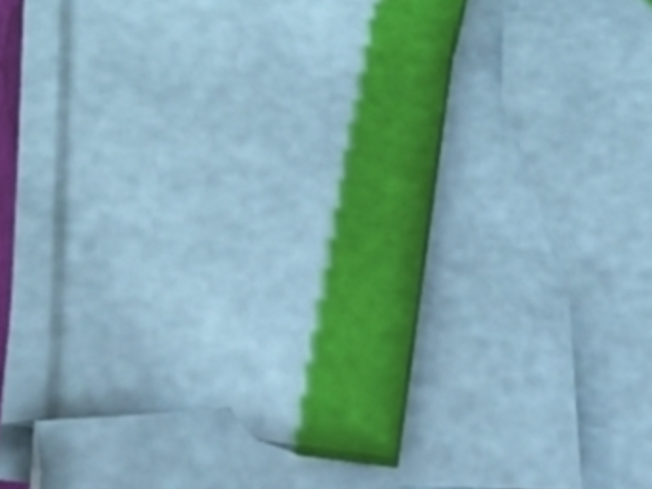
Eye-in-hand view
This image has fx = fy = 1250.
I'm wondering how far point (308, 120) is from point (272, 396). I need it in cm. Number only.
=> 4.3
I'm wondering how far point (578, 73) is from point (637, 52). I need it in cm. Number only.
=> 1.0
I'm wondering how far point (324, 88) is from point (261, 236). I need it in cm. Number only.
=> 2.6
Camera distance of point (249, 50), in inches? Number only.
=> 7.6
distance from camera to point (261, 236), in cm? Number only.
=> 18.4
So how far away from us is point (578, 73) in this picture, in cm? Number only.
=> 20.5
